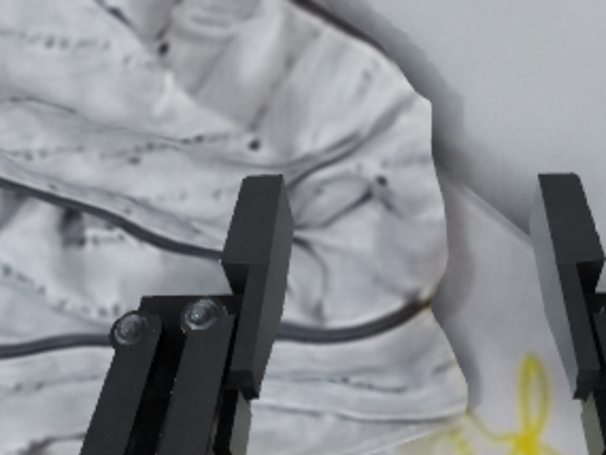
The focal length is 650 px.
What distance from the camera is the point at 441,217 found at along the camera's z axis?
0.145 meters

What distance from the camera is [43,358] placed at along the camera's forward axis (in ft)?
0.536

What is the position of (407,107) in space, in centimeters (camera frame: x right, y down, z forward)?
(2.4, -2.7, 14.3)

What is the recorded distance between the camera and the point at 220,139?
5.85 inches

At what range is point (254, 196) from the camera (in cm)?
11.7

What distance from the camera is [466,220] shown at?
15.0 centimetres

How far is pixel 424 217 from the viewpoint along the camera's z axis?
146mm

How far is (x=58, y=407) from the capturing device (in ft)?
0.540

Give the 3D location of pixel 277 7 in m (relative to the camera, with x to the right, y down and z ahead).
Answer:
(-0.005, -0.050, 0.144)

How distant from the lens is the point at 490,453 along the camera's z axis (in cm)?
15.6

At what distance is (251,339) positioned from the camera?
0.100m

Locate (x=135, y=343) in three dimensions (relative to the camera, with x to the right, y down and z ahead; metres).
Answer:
(-0.023, 0.016, 0.102)
